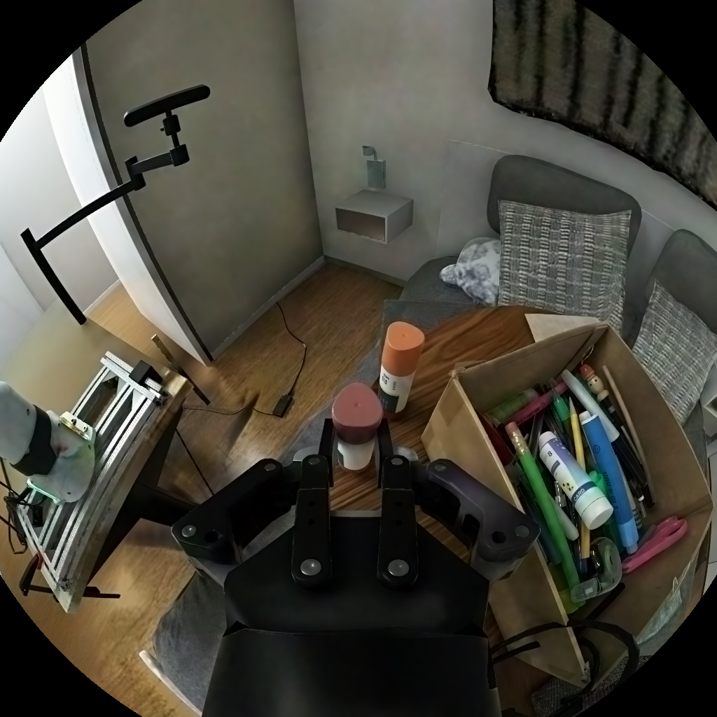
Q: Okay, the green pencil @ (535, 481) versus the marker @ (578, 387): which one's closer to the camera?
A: the green pencil
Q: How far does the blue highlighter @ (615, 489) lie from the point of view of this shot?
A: around 14.6 cm
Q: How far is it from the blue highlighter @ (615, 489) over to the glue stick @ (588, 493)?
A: around 5.3 cm
